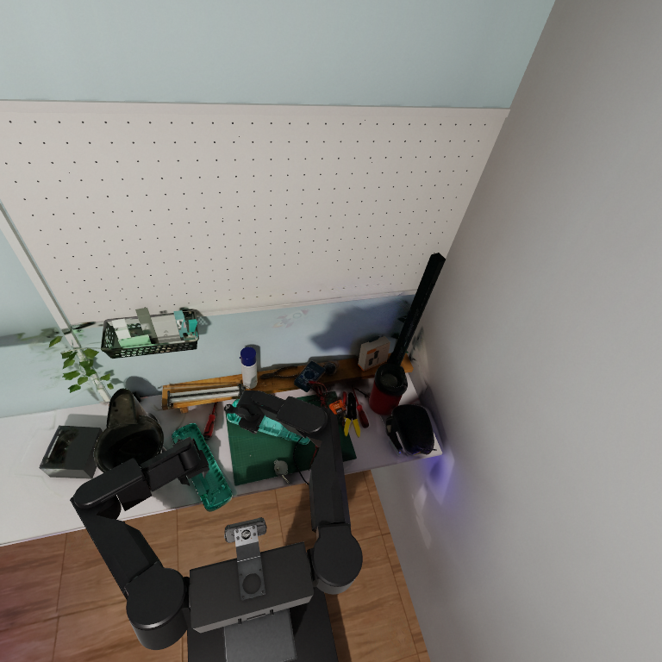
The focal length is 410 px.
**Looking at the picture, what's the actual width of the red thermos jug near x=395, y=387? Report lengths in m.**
About 0.12 m

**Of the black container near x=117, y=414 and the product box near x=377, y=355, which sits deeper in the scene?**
The product box

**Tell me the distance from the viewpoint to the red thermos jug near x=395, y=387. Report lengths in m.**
About 1.56 m

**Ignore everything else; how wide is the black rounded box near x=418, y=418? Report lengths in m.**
About 0.18 m

